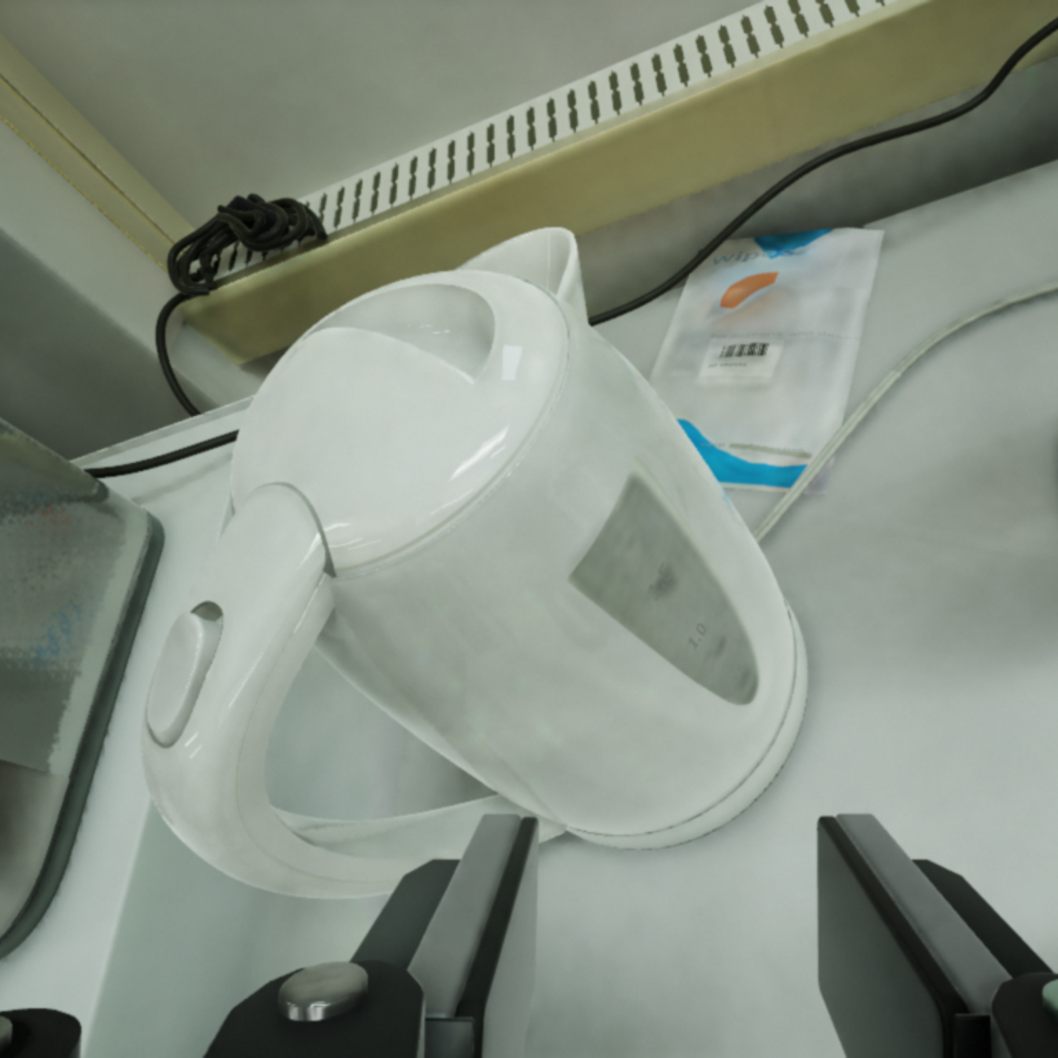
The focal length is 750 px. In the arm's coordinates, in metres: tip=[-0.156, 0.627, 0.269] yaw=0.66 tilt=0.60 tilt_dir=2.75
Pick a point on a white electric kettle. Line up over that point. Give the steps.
White electric kettle: at (569, 657)
Spot straight below the gripper: (860, 972)
Gap right in the picture ~ -0.052 m
Gap up in the picture ~ 0.070 m
Picture right, in the arm's axes = (cos(yaw), sin(yaw)) = (cos(0.66), sin(0.66)) = (0.790, 0.613)
Picture up, in the arm's axes = (-sin(yaw), cos(yaw)) = (-0.613, 0.790)
Move = gap right * picture right + gap up * picture up = -0.052 * (0.790, 0.613) + 0.070 * (-0.613, 0.790) = (-0.084, 0.023) m
New position = tip + move = (-0.156, 0.627) + (-0.084, 0.023) = (-0.240, 0.650) m
Distance to move = sqrt((-0.084)**2 + 0.023**2) = 0.087 m
Lined up before the move (within 0.02 m)? 0.087 >= 0.02, so no
